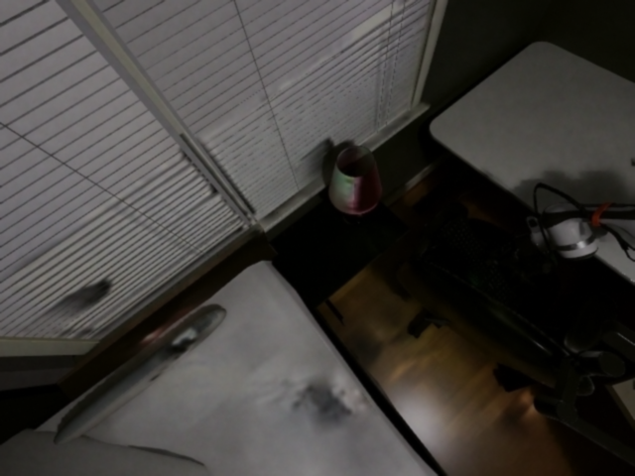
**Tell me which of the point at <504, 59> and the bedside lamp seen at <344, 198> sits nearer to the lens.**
the bedside lamp seen at <344, 198>

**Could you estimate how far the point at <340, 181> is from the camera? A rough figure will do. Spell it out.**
thirty-five inches

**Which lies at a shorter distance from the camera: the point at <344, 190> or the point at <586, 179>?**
the point at <344, 190>

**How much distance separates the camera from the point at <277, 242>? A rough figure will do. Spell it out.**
forty-seven inches

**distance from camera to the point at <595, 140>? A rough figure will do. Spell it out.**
forty-four inches

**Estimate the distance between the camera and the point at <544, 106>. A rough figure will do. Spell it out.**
forty-seven inches

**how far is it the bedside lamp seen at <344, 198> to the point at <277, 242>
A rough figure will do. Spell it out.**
sixteen inches

